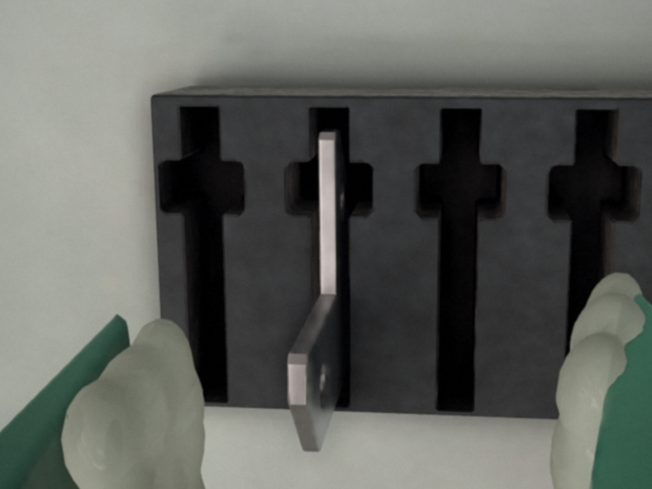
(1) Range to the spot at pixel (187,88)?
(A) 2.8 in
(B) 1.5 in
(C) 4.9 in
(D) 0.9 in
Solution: (C)
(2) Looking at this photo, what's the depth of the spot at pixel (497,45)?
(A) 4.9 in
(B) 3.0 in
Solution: (A)
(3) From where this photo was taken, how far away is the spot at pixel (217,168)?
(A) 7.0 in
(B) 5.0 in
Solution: (B)
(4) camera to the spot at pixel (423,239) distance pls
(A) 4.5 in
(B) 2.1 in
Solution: (A)
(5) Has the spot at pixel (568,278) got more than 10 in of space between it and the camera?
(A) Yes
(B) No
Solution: (B)
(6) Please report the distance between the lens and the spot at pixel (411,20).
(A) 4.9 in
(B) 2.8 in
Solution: (A)
